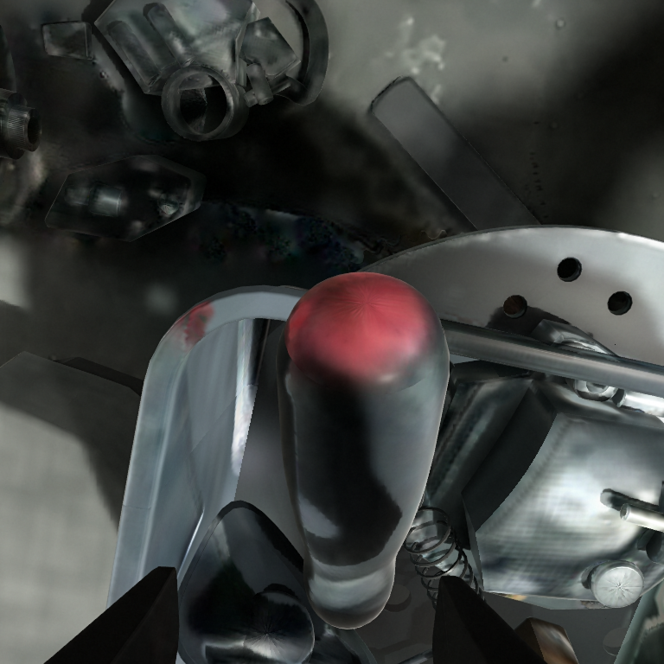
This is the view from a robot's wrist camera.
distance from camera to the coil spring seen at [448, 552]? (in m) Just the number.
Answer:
0.182
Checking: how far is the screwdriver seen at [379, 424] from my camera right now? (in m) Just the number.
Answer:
0.099
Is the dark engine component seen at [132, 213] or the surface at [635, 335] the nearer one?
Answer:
surface at [635, 335]
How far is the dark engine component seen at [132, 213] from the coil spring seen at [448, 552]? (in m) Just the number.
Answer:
0.266
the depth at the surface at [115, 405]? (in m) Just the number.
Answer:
0.363
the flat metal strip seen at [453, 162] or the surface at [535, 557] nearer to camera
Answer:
surface at [535, 557]
